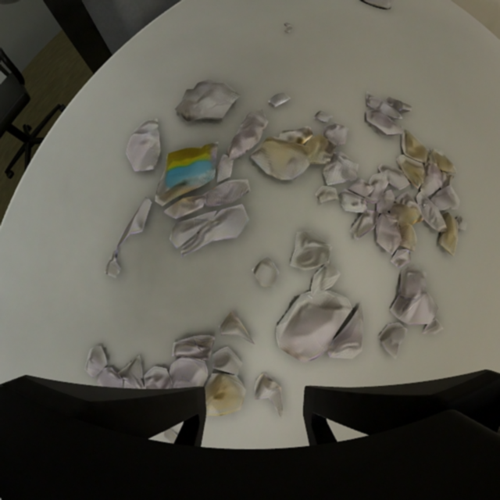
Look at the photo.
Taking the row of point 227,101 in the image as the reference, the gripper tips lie below it.
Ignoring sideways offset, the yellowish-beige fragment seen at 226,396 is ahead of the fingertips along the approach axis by 6.9 centimeters.
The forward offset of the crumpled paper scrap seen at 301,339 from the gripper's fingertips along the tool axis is 6.8 centimeters.
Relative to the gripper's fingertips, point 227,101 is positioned 2.0 centimeters to the left, 19.5 centimeters up and 6.5 centimeters forward.
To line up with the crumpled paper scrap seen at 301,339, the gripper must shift right.
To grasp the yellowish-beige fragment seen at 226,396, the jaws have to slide left.
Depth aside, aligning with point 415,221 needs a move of 13.3 centimeters to the right and 9.6 centimeters up.
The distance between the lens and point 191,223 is 17.3 centimeters.
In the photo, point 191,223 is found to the left of the gripper.
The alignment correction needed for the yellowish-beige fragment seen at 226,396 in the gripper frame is 1.9 centimeters to the left and 3.3 centimeters down.
